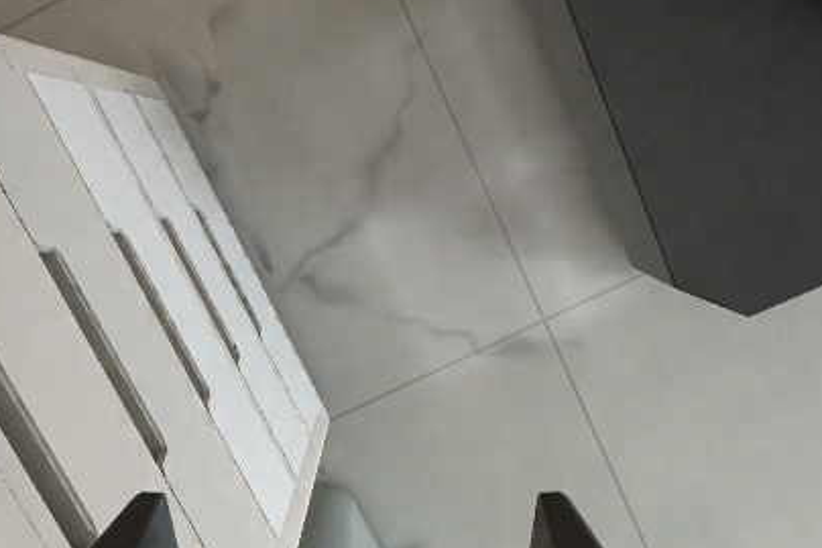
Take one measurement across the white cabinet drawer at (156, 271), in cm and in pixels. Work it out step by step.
Real size ≈ 41.6 cm
Endpoints: (52, 77), (286, 510)
Size in the image = √((286 - 52)² + (510 - 77)²) = 492 px
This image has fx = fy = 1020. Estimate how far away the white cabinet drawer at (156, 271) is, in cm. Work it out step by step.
Distance from the camera = focal length × real size / size in the image = 1020 × 41.6 / 492 = 86.2 cm
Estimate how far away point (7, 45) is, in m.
0.763
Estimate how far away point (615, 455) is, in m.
1.381
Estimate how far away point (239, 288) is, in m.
1.175
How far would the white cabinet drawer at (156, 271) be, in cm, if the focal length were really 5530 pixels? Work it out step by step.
Distance from the camera = focal length × real size / size in the image = 5530 × 41.6 / 492 = 467.6 cm
